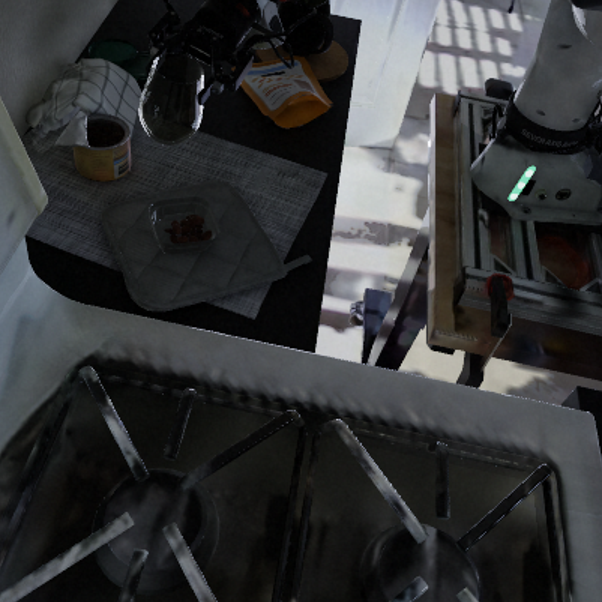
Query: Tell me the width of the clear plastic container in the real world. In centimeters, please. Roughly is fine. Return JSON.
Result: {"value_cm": 10}
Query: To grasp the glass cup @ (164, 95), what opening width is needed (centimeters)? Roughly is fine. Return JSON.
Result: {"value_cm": 8}
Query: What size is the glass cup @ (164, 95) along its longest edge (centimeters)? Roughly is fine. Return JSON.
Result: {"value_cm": 13}
